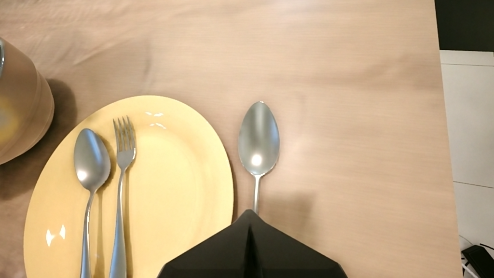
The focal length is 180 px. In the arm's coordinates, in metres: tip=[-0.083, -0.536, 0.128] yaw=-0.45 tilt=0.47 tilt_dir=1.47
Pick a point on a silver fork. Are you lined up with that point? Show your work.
Silver fork: at (118, 243)
Spot straight below the gripper: (258, 209)
Offset right in the image ≈ -0.136 m
Offset up in the image ≈ -0.032 m
Image right, in the arm's axes = (cos(yaw), sin(yaw)) = (cos(-0.45), sin(-0.45)) = (0.900, -0.435)
Image up, in the arm's axes = (-sin(yaw), cos(yaw)) = (0.435, 0.900)
Move = offset right × image right + offset up × image up = -0.136 × (0.900, -0.435) + (-0.032) × (0.435, 0.900) = (-0.136, 0.030) m
New position = tip + move = (-0.083, -0.536) + (-0.136, 0.030) = (-0.219, -0.506) m
Distance to move = √((-0.136)² + 0.030²) = 0.139 m
Lined up (within 0.02 m)? 0.139 ≥ 0.02, so no
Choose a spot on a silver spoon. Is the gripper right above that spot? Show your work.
Silver spoon: at (263, 126)
Spot straight below the gripper: (258, 209)
Offset right in the image ≈ 0.006 m
Offset up in the image ≈ 0.079 m
Image right, in the arm's axes = (cos(yaw), sin(yaw)) = (cos(-0.45), sin(-0.45)) = (0.900, -0.435)
Image up, in the arm's axes = (-sin(yaw), cos(yaw)) = (0.435, 0.900)
Move = offset right × image right + offset up × image up = 0.006 × (0.900, -0.435) + 0.079 × (0.435, 0.900) = (0.040, 0.068) m
New position = tip + move = (-0.083, -0.536) + (0.040, 0.068) = (-0.043, -0.468) m
Distance to move = √(0.040² + 0.068²) = 0.079 m
Lined up (within 0.02 m)? 0.079 ≥ 0.02, so no
